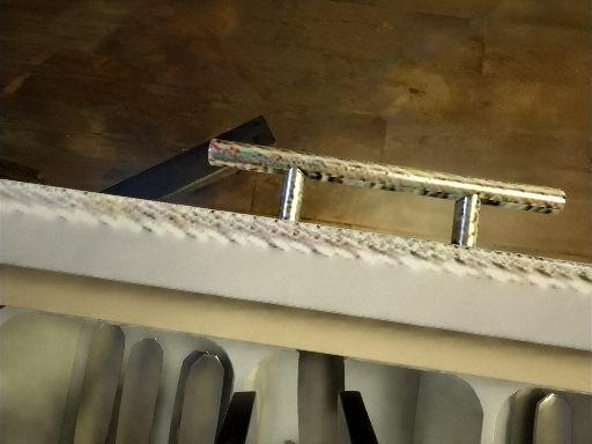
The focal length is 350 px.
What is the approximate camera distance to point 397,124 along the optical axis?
0.950 metres

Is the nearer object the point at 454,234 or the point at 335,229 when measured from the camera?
the point at 335,229

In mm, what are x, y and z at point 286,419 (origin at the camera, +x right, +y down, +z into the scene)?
(-5, 98, 176)

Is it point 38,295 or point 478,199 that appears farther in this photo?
point 478,199

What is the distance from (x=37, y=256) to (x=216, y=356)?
0.111 metres

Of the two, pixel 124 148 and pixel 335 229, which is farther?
pixel 124 148

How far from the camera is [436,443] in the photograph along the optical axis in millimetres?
155

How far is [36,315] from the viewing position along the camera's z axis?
0.473 feet

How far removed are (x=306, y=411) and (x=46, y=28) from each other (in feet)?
4.108

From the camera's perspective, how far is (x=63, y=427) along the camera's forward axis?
17.5cm

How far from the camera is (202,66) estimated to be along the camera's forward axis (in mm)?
966

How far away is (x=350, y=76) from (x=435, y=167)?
0.334 meters

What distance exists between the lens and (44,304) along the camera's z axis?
0.100m

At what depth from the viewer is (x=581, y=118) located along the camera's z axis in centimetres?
94.8

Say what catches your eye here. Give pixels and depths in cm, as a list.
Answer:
- drawer [302,283]: 7.8 cm

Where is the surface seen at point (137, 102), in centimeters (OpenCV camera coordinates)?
(-43.2, -32.5, 95.9)

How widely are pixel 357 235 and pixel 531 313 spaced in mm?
41

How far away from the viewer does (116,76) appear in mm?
965
